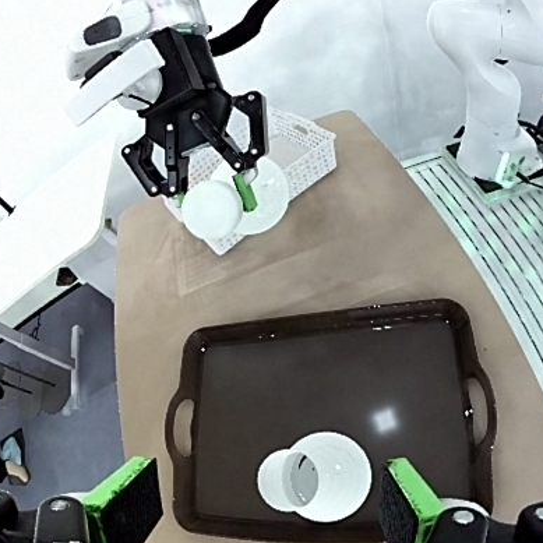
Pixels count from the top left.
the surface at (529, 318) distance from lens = 49.7 cm
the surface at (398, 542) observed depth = 6.4 cm
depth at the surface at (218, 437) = 41.6 cm
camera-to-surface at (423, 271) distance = 45.6 cm
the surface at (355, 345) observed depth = 42.7 cm
